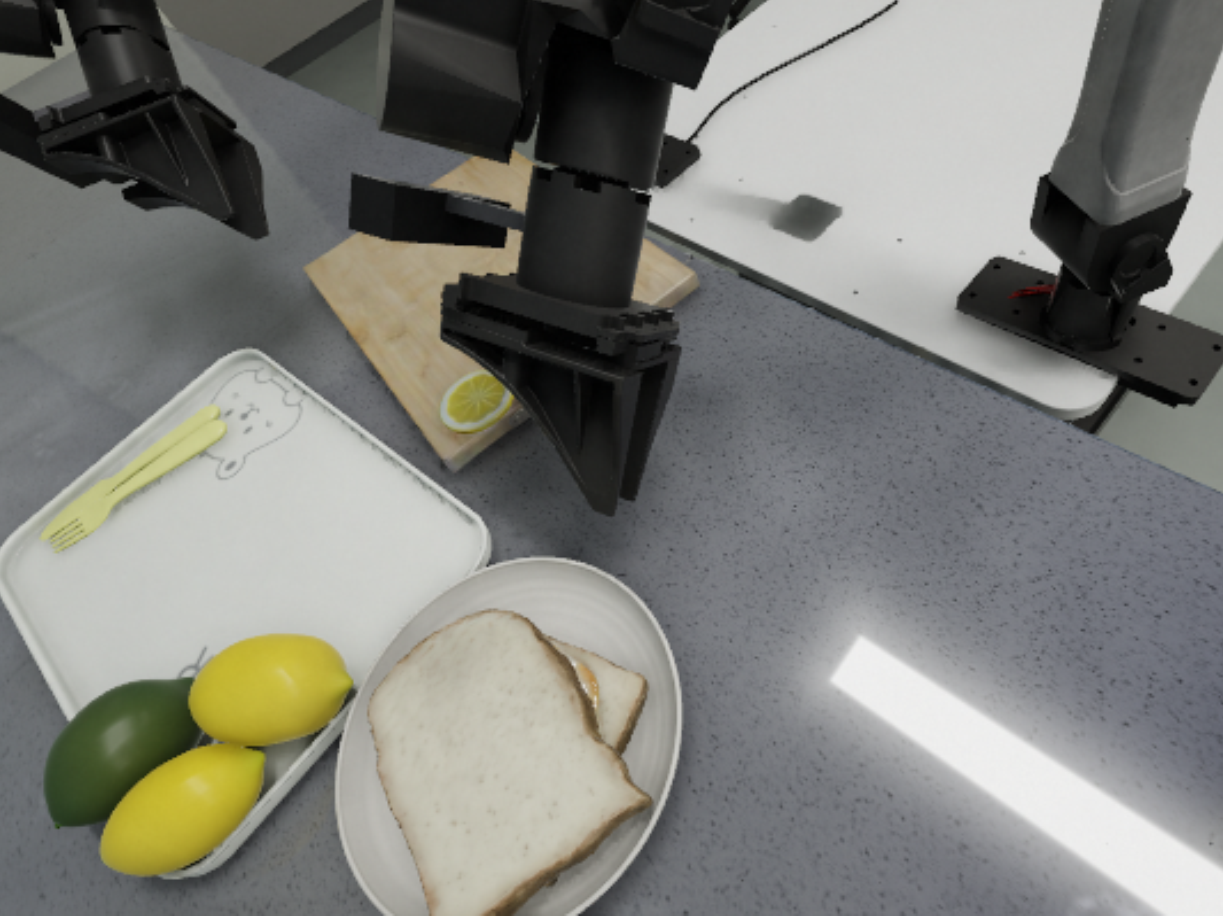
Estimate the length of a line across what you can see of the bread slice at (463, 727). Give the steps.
Actual span: about 13.9 cm
Edge pixels: (415, 645), (554, 879)
Apparent span = sqrt((554 - 415)^2 + (879 - 645)^2) = 272 px
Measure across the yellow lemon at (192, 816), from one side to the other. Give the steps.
Actual span: about 5.3 cm
Edge pixels: (149, 773), (220, 844)
Apparent span = sqrt((220 - 149)^2 + (844 - 773)^2) = 100 px
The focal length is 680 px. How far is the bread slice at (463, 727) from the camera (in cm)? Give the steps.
Depth = focal length * actual span / apparent span = 680 * 13.9 / 272 = 34.8 cm
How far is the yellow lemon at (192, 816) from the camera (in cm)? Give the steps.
Depth = focal length * actual span / apparent span = 680 * 5.3 / 100 = 36.0 cm
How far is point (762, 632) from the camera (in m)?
0.392
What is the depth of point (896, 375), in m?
0.468
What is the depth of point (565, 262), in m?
0.307
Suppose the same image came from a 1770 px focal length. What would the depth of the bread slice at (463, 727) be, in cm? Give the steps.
Depth = focal length * actual span / apparent span = 1770 * 13.9 / 272 = 90.5 cm
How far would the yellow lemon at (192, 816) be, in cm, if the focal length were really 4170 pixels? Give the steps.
Depth = focal length * actual span / apparent span = 4170 * 5.3 / 100 = 221.0 cm
